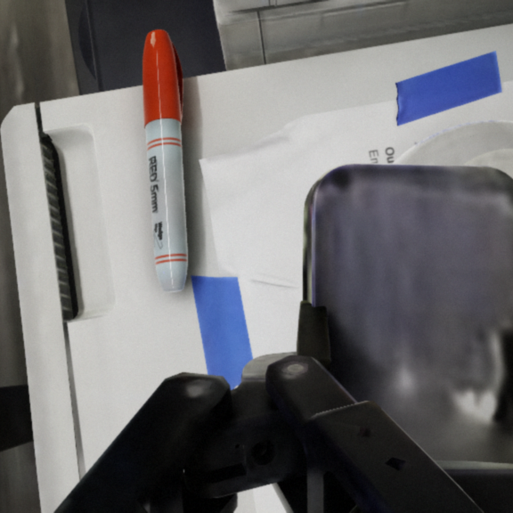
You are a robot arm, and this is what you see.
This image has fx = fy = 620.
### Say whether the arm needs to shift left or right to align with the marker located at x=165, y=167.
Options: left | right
left

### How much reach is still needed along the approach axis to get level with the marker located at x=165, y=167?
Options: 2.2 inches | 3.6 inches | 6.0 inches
6.0 inches

